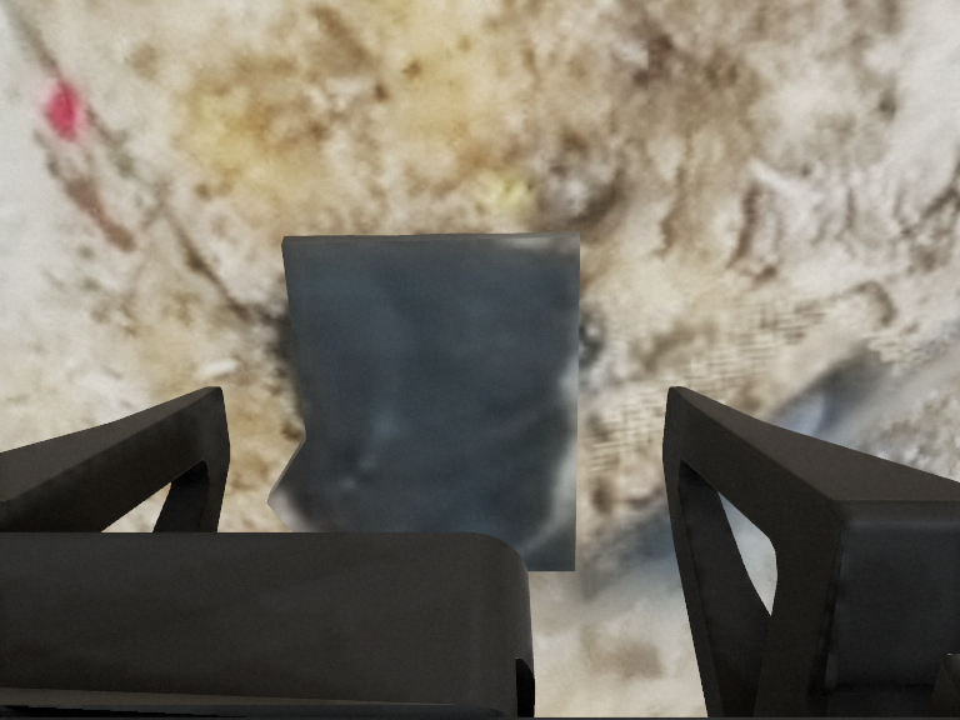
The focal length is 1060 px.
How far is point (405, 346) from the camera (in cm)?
18.7
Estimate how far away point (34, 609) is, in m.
0.096
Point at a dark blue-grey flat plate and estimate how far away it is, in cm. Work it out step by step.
Position in the image: (403, 434)
Edges: (301, 397), (577, 401)
Size in pixels = sqrt((577 - 301)^2 + (401 - 397)^2) = 276 px
True size: about 5.0 cm
Depth = focal length * true size / size in pixels = 1060 * 5.0 / 276 = 19.2 cm
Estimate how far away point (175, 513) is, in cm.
16.7
